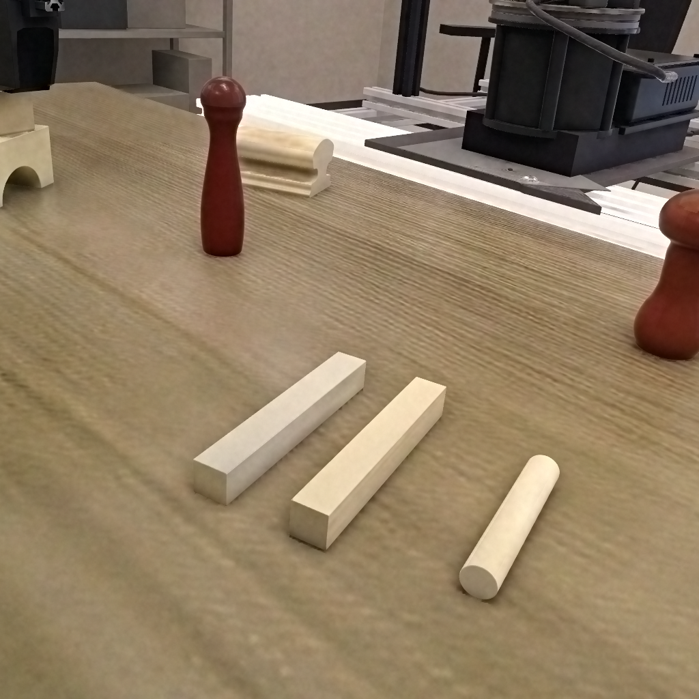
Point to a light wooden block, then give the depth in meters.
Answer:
[274, 170], 0.425 meters

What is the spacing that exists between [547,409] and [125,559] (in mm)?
131

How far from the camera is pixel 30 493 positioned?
177 mm

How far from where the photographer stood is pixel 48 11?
0.329 metres

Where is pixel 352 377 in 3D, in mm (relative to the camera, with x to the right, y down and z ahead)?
(1, 8, 224)

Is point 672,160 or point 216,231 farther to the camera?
point 672,160

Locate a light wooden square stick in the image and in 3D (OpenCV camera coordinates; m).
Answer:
(332, 485), at (-0.004, 0.031, 0.172)

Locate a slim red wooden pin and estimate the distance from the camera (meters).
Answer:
[219,209], 0.314 meters

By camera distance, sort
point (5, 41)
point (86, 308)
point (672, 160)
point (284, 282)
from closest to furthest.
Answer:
point (86, 308) < point (284, 282) < point (5, 41) < point (672, 160)

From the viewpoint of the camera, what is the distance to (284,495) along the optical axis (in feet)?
0.605

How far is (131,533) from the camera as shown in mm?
168

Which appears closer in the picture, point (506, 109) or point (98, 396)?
point (98, 396)

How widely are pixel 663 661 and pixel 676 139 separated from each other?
20.68 inches

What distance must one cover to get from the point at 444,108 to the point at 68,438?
0.621m

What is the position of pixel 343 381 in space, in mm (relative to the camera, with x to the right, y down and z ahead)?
(-2, 9, 219)

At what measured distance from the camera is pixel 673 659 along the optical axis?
14.9 centimetres

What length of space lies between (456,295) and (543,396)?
0.262 ft

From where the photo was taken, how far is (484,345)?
0.268m

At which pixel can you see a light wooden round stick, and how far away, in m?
(482, 571), 0.156 m

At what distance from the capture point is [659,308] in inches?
10.47

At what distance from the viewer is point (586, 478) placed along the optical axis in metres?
0.201
